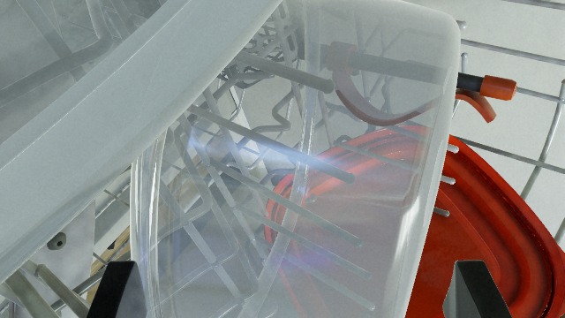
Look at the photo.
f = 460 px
Input: What's the distance from the claw tips to the point at 473,59? Spell it out.
Output: forty-four centimetres
Input: What's the distance from the claw tips to the dishwasher rack located at 107,192? Spell it out.
Output: forty-three centimetres
Input: What's the distance from the claw tips to the point at 456,156? Spell it out.
Output: twenty-three centimetres
Input: What's the distance from the claw tips to the point at 518,200? Spell it out.
Output: twenty-two centimetres
